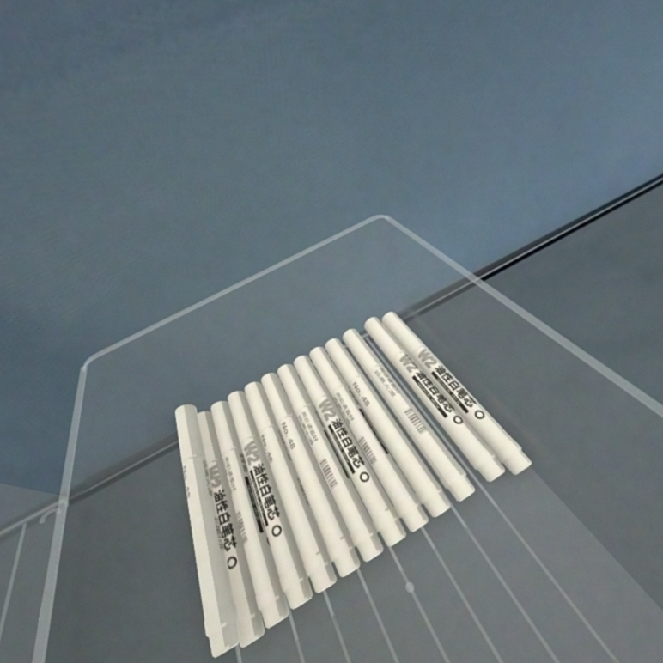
[INFO] greater camera distance (the surface at (287, 549), the surface at (433, 395)): the surface at (433, 395)
[INFO] the surface at (344, 541) observed depth: 13.1 centimetres
[INFO] depth to the surface at (389, 398): 17.7 centimetres
[INFO] distance from camera to the surface at (238, 621): 12.1 centimetres
